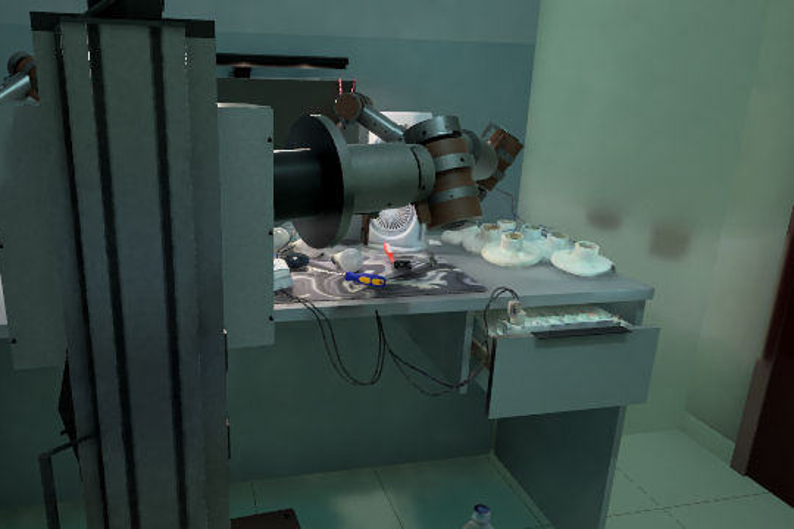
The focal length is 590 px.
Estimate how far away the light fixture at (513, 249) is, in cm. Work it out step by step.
Actual size ~ 13.9 cm
Opposite edges: (481, 249), (540, 249)
Size in the image = 540 - 481 = 59 px
Depth = focal length * actual size / size in the image = 590 * 13.9 / 59 = 139.0 cm
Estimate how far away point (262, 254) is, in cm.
67.8
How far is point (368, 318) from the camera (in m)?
1.719
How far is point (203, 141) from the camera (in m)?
0.512
